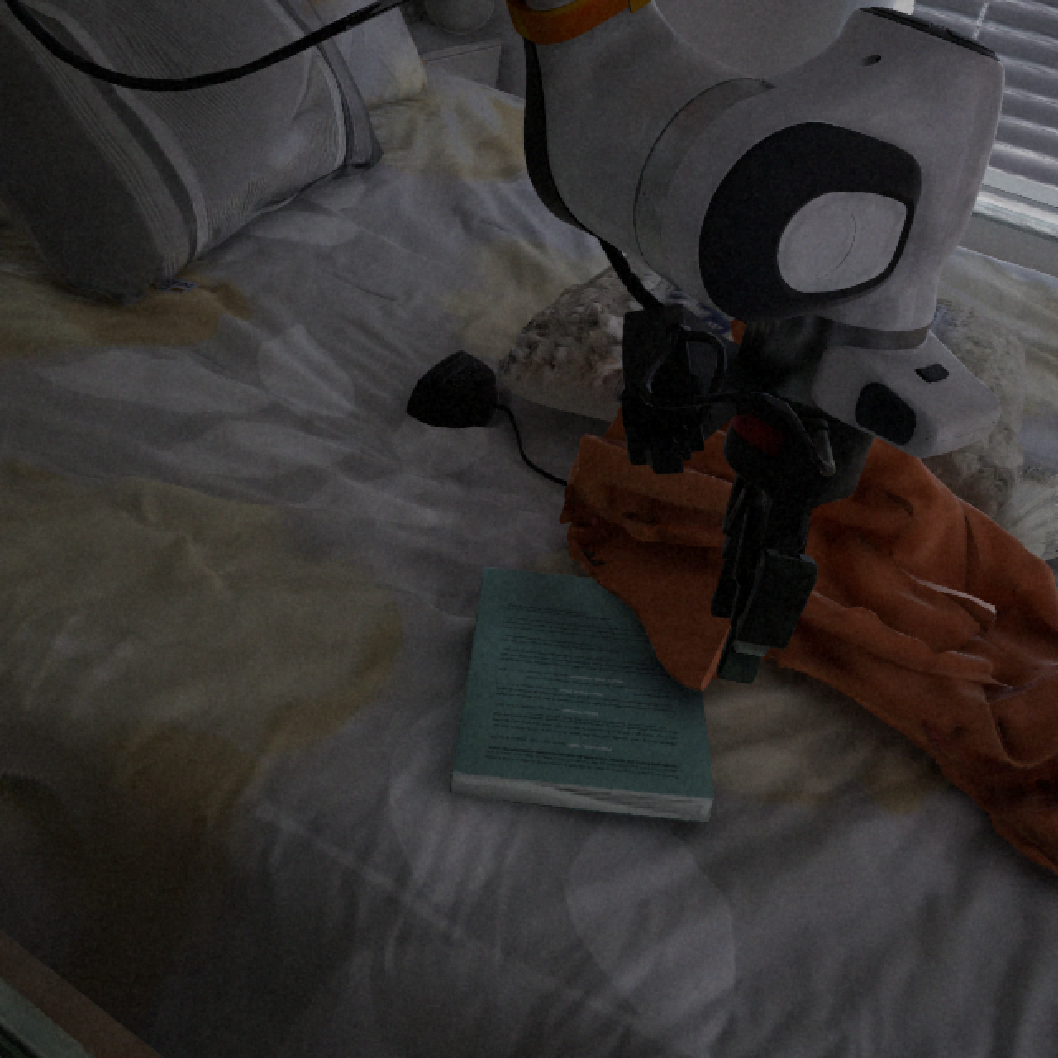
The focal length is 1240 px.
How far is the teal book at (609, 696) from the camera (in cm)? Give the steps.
True size ≈ 16.0 cm
Opposite edges: (466, 680), (703, 707)
Size in pixels = √((703 − 466)² + (707 − 680)²) = 239 px
Distance from the camera = focal length × true size ÷ size in pixels = 1240 × 16.0 ÷ 239 = 83.0 cm
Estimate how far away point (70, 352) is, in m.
1.132
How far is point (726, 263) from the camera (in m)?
0.511
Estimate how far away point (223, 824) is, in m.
0.734
